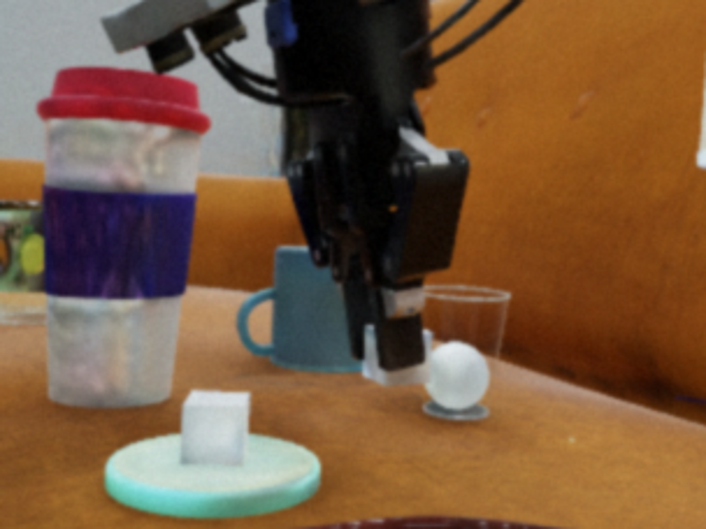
how long is the thing, the white cup at (119, 219)
Answer: 0.154 metres
Would you mind estimating how wide the white cup at (119, 219) is?
Answer: 0.077 metres
Checking: how far is the white block at (421, 377) from my camera right now?
Answer: 0.427 metres
Can you tell how far the dark brown lamp cord at (402, 525) is from the camera?
Answer: 0.273 metres
